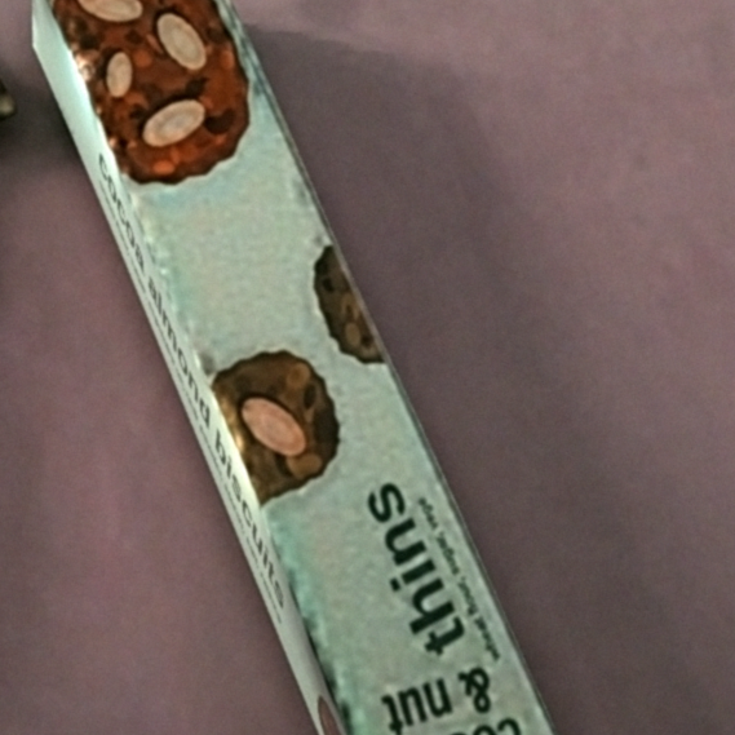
From the viewpoint of this photo, point <499, 446> is 0.521 metres away.
Along the camera's viewing axis, point <718, 377> is 0.536 metres out.
Measured in 3D, the distance from point <208, 88> to point <632, 424> is 0.139 metres.
